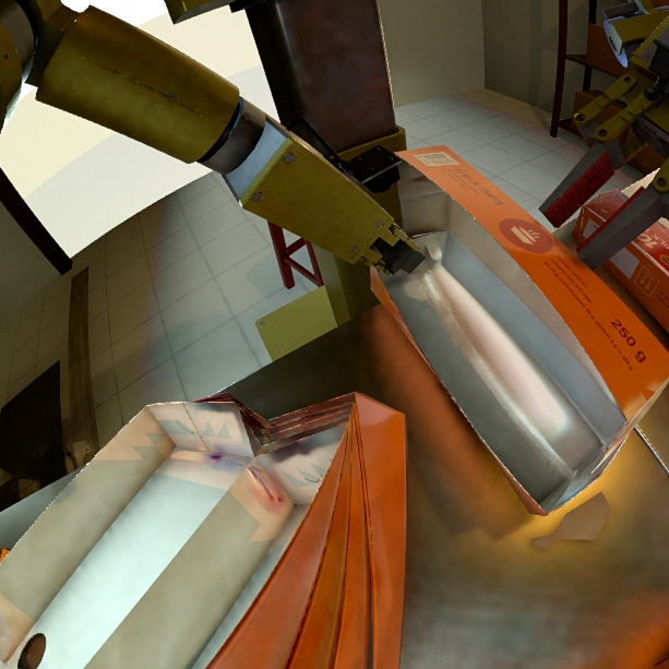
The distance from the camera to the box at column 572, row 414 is 23.6 centimeters.
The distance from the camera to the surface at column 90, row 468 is 20.2 centimeters.
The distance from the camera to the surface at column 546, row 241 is 16.8 centimeters.
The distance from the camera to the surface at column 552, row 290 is 14.4 centimeters.
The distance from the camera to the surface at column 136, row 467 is 23.3 centimeters.
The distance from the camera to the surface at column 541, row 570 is 18.2 centimeters.
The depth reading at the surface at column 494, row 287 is 28.7 centimeters.
